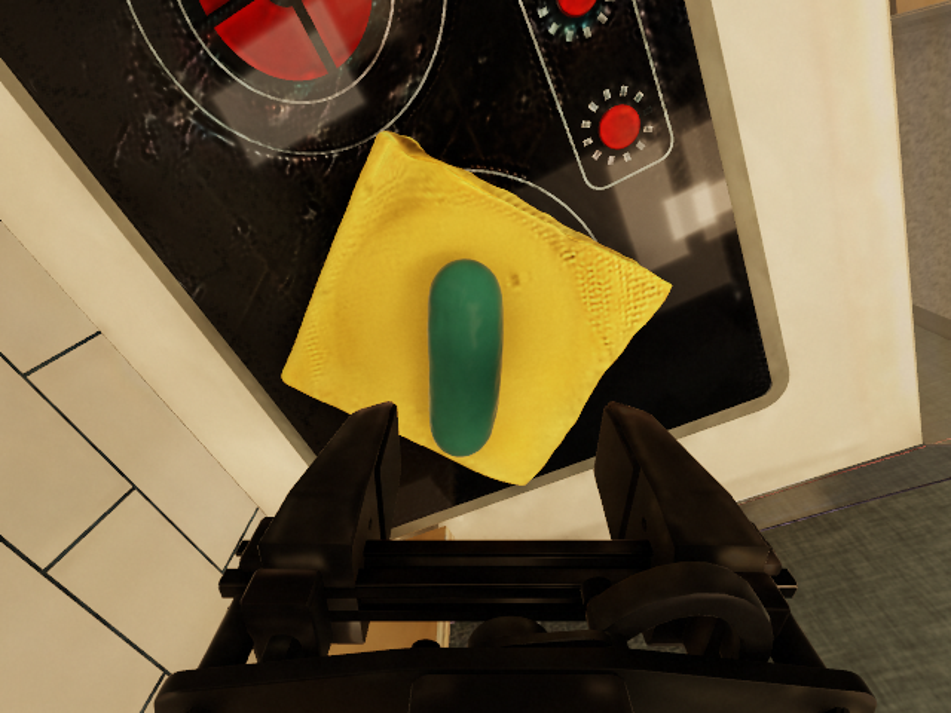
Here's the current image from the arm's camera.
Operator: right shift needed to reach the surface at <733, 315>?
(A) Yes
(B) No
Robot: A
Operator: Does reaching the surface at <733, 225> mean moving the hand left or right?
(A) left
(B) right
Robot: B
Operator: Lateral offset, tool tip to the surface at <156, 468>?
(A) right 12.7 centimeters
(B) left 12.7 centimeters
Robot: B
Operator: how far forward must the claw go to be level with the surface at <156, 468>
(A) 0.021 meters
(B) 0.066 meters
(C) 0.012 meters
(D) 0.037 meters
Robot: D
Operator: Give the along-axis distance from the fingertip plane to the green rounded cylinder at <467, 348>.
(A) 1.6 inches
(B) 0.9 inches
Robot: B
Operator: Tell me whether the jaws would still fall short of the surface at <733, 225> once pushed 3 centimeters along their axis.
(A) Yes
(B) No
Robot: A
